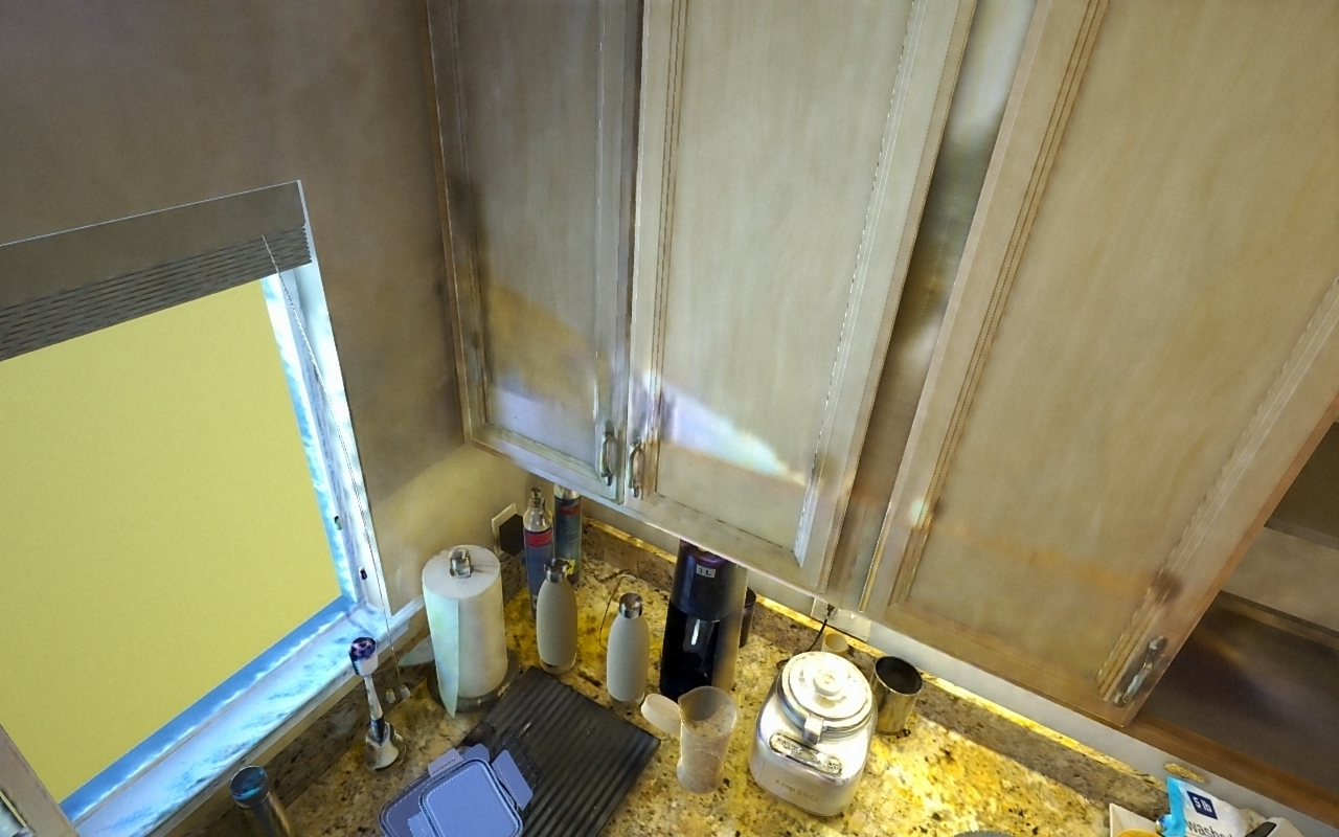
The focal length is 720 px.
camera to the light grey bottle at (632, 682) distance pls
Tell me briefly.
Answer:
1.39 m, roughly.
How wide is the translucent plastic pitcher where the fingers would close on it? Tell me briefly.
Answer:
Approximately 0.09 m.
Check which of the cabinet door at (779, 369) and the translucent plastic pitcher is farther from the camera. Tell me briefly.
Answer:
The translucent plastic pitcher, by depth.
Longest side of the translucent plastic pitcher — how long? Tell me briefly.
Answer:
0.20 m, roughly.
